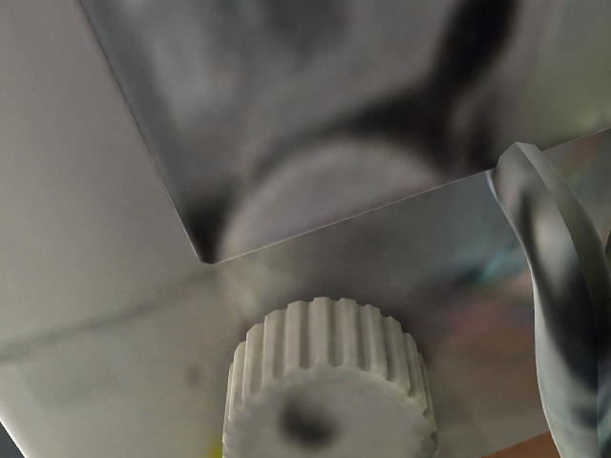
Operator: Of point x=469, y=89 and point x=60, y=301, is the latter farther from the camera?
Robot: Yes
Operator: How much more remote from the camera is point x=11, y=402 than point x=49, y=92? No need to be exact. Write numbers in words.
Robot: Three centimetres
Operator: At what distance from the camera does point x=74, y=339 appear? No need to be exact. Write numbers in words.
Robot: Fifteen centimetres
Operator: Guess how far point x=384, y=170 is from the lens. No need to be exact. Write numbers in words.
Robot: Twelve centimetres
Operator: Give me the direct distance from point x=60, y=301 to point x=74, y=339. No need to be exact. Write numbers in words.
Robot: One centimetre
Operator: Estimate the distance between the camera and point x=430, y=333. No need to be exact. Write numbers in words.
Robot: Fifteen centimetres
